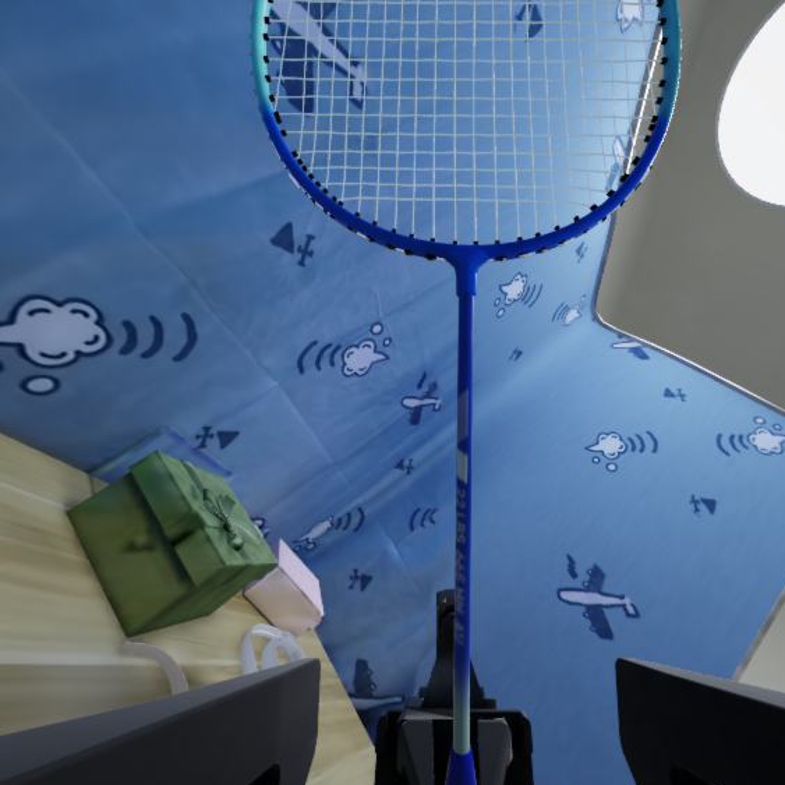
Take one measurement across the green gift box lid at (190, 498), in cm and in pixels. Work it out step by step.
True size ≈ 17.4 cm
Endpoints: (162, 451), (241, 581)
Size in pixels = √((241 - 162)² + (581 - 451)²) = 152 px
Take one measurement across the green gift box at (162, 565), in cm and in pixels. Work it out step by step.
True size ≈ 17.9 cm
Endpoints: (111, 483), (195, 618)
Size in pixels = √((195 - 111)² + (618 - 483)²) = 159 px
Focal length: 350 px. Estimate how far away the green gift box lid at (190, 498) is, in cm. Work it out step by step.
Distance from the camera = focal length × true size / size in pixels = 350 × 17.4 / 152 = 40.1 cm
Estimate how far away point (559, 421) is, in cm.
97.6
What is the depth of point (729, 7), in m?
1.123
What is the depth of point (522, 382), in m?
1.079
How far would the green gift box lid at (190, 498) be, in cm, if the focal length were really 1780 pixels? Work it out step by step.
Distance from the camera = focal length × true size / size in pixels = 1780 × 17.4 / 152 = 203.8 cm
